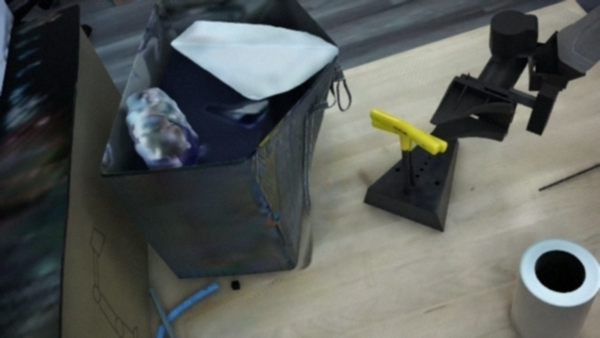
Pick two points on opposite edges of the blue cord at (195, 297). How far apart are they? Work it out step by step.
True size ≈ 10.0 cm
Edges: (167, 318), (217, 283)
Size in pixels = √((217 − 167)² + (318 − 283)²) = 61 px
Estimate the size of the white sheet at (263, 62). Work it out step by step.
True size ≈ 22.3 cm
Edges: (177, 50), (318, 70)
Size in pixels = √((318 − 177)² + (70 − 50)²) = 142 px
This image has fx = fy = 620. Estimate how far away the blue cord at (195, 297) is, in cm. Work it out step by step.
Depth = focal length × true size ÷ size in pixels = 620 × 10.0 ÷ 61 = 101.6 cm
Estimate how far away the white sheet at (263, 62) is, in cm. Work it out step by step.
Depth = focal length × true size ÷ size in pixels = 620 × 22.3 ÷ 142 = 97.4 cm
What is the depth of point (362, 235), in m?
1.089
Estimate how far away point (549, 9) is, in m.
1.337
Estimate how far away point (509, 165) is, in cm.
111.7
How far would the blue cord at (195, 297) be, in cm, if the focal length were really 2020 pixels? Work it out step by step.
Depth = focal length × true size ÷ size in pixels = 2020 × 10.0 ÷ 61 = 331.1 cm
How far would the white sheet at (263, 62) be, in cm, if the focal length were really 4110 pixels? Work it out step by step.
Depth = focal length × true size ÷ size in pixels = 4110 × 22.3 ÷ 142 = 645.4 cm
